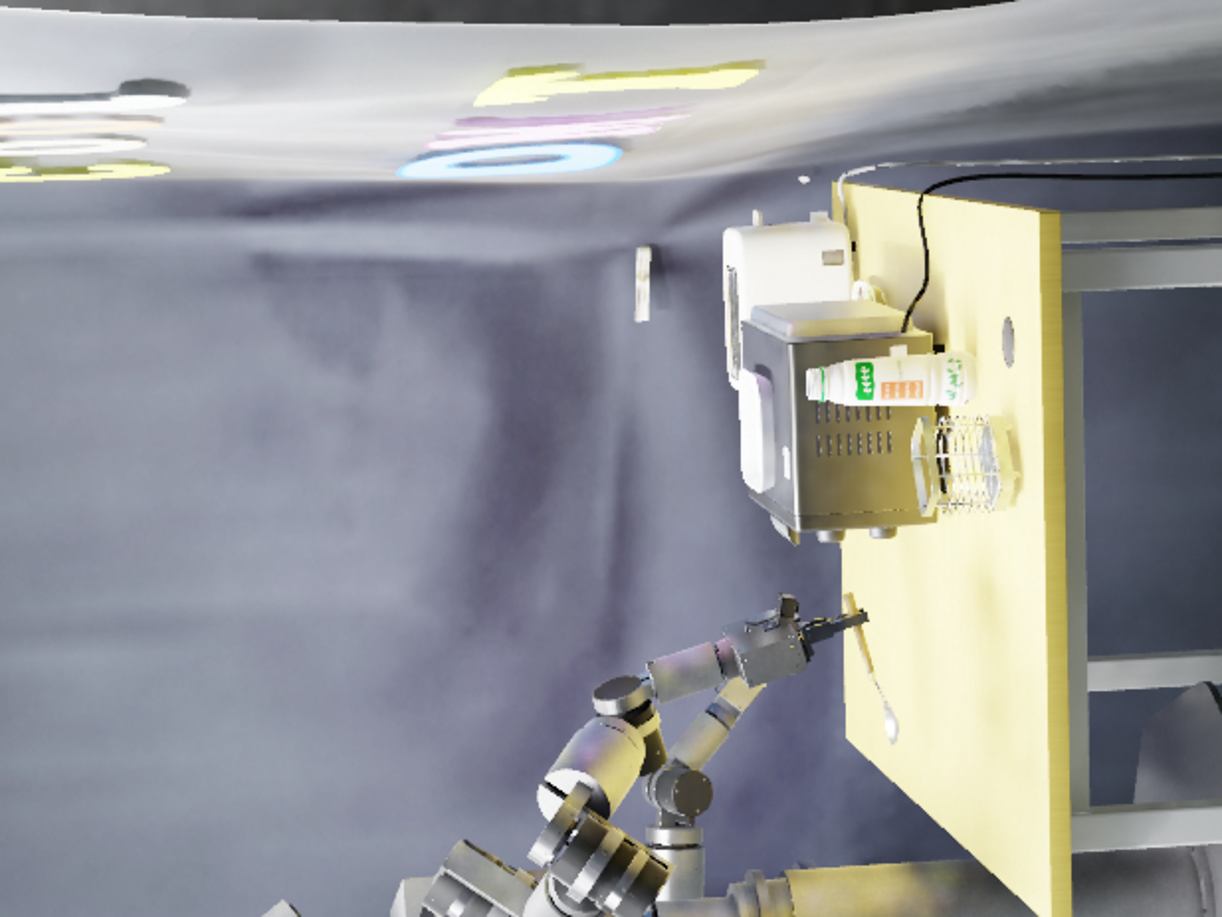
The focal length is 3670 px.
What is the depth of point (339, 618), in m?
5.597
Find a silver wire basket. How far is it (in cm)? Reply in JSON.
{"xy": [995, 444], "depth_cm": 417.0}
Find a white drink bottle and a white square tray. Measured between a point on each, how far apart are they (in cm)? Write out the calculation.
White drink bottle: at (955, 375), depth ≈ 427.5 cm
White square tray: at (751, 460), depth ≈ 465.3 cm
Difference in the image plane ≈ 24.9 cm
Depth difference = 465.3 − 427.5 = 37.8 cm
Straight-line distance = √(difference in the image plane² + depth difference²) = √(24.9² + 37.8²) = 45.3 cm
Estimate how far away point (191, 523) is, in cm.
552.2
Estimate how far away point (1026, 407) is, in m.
4.053
